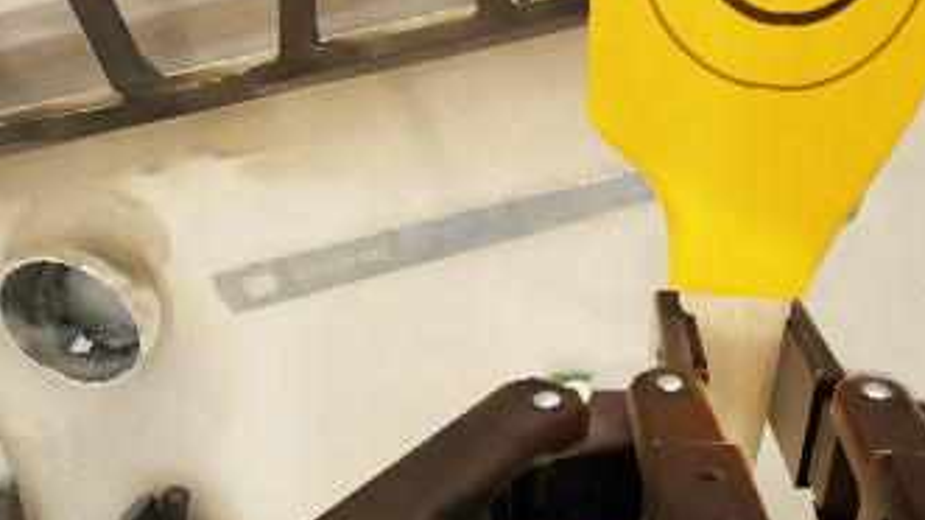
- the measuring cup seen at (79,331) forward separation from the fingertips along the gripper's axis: 190 mm
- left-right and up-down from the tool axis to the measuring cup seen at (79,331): 260 mm left, then 90 mm down
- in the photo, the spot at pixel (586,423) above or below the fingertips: below
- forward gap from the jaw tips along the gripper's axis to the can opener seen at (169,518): 191 mm
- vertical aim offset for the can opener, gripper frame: 199 mm down
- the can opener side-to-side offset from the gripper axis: 242 mm left
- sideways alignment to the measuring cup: 260 mm left
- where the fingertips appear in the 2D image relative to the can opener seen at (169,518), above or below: above
